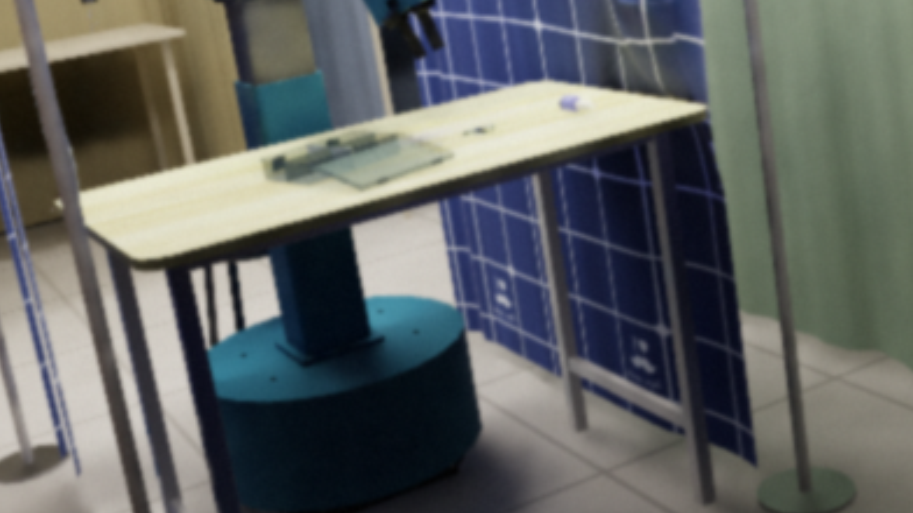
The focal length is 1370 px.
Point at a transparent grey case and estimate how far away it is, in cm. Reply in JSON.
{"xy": [376, 152], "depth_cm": 225.0}
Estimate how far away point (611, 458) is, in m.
2.755
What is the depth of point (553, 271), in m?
2.813
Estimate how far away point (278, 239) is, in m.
2.042
